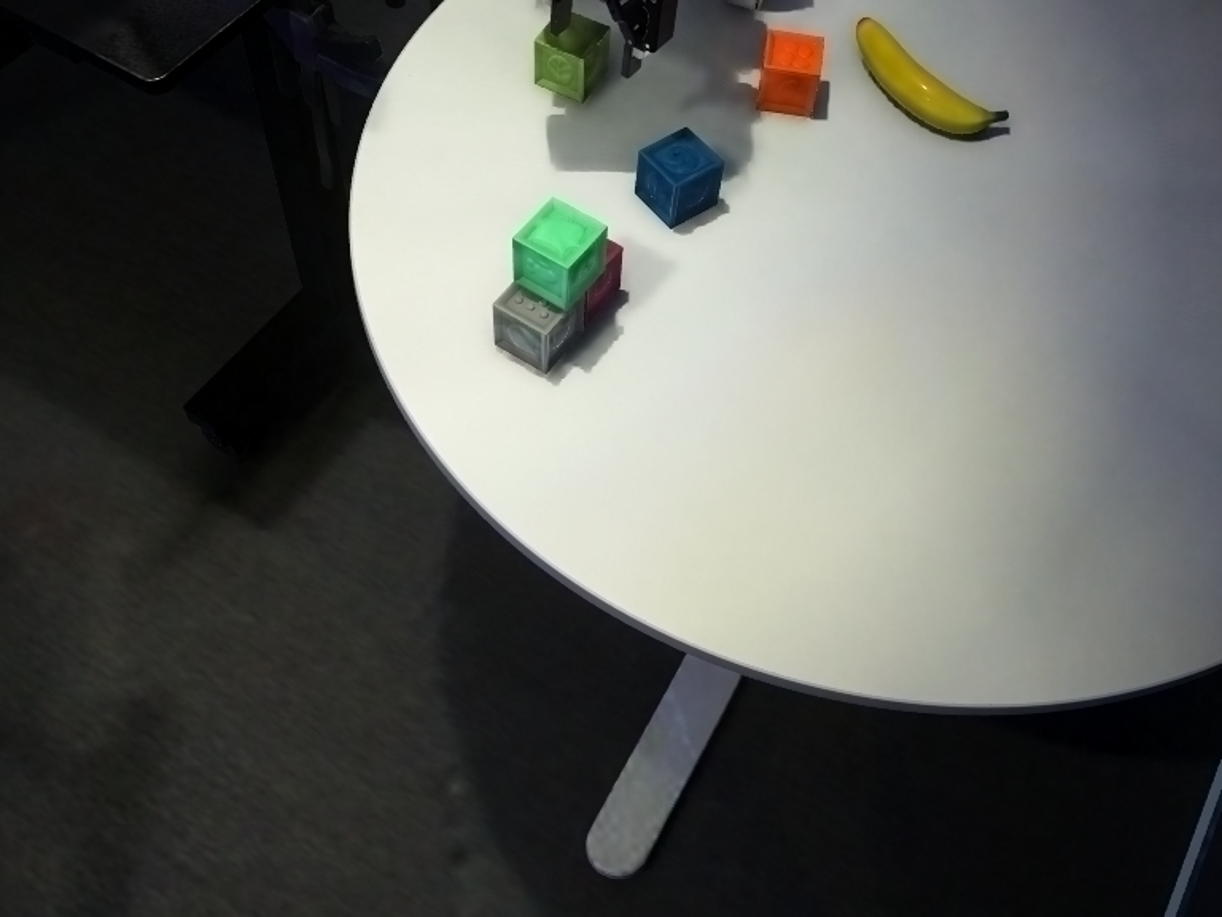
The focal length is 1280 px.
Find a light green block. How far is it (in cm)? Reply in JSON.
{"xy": [575, 78], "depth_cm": 121.3}
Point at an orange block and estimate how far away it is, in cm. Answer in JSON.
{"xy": [794, 72], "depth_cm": 118.9}
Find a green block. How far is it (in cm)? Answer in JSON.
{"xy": [557, 250], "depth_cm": 99.3}
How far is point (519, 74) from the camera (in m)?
1.25
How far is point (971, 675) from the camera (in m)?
0.93
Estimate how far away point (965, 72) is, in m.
1.28
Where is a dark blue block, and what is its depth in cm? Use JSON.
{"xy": [664, 164], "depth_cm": 112.2}
